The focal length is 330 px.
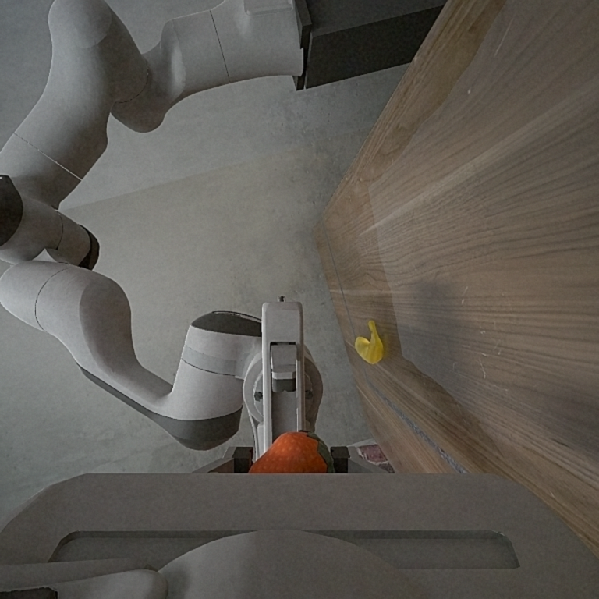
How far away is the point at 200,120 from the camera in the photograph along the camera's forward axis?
3.627 feet

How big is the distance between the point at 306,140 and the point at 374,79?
317 millimetres

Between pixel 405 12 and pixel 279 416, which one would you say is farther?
pixel 405 12

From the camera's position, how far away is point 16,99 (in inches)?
42.28

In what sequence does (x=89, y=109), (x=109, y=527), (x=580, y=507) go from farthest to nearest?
(x=89, y=109) > (x=580, y=507) > (x=109, y=527)

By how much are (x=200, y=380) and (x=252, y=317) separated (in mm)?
111

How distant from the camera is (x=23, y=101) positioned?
1.07m

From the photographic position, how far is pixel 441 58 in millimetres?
254

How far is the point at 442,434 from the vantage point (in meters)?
0.48

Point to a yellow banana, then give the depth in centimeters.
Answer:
(373, 355), 65.4 centimeters

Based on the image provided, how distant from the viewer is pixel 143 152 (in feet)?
3.61

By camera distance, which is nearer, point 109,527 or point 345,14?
point 109,527

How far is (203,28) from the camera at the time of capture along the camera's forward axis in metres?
0.55

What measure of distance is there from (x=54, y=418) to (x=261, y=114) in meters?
1.25

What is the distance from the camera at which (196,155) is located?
1109 millimetres

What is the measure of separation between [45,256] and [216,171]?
715 millimetres

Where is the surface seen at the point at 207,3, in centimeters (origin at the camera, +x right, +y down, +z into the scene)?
(-30.5, -98.4, 109.3)

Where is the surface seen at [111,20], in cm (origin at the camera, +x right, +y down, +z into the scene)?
(-28.1, -41.7, 49.2)
